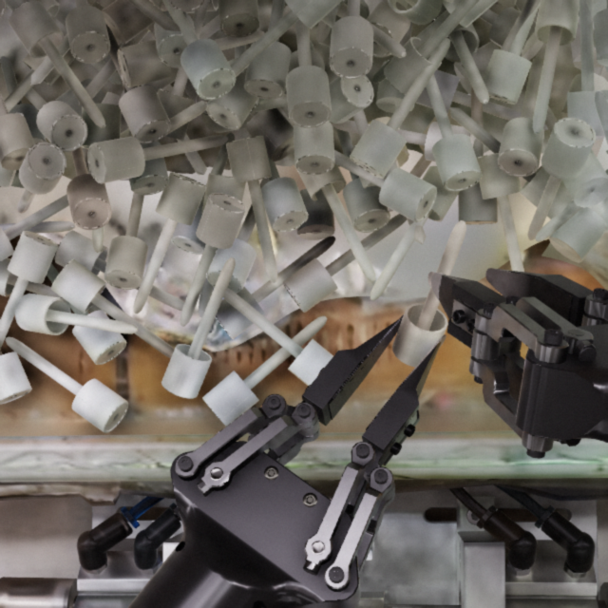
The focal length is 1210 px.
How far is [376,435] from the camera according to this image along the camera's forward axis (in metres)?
0.502

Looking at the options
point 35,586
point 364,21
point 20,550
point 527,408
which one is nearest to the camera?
point 527,408

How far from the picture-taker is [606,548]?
2.237 ft

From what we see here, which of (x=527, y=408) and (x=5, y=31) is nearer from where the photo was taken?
(x=527, y=408)

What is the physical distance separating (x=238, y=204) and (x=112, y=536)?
0.177 m

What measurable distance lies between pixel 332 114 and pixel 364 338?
11.5 centimetres

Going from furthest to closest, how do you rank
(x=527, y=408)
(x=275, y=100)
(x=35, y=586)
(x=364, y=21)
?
(x=35, y=586)
(x=275, y=100)
(x=364, y=21)
(x=527, y=408)

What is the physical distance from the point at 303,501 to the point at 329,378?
0.055 metres

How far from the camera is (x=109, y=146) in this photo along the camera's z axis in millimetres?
574

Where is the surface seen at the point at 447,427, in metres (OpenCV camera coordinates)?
(0.072, 0.062, 0.602)

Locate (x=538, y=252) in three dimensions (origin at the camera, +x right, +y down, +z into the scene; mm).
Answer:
(120, -26, 620)

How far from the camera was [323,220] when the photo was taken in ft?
2.020

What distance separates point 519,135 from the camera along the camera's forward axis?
569 mm

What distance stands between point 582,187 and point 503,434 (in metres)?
0.124

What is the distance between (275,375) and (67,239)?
0.421 feet

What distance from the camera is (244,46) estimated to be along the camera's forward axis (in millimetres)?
623

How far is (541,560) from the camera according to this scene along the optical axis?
23.86 inches

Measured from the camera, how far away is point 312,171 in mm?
594

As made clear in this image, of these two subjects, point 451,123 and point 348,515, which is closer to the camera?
point 348,515

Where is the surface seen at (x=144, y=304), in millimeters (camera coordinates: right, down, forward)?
(-81, 0, 619)

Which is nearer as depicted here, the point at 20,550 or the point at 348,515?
the point at 348,515

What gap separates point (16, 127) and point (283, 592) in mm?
272

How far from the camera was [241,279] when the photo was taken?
604 mm
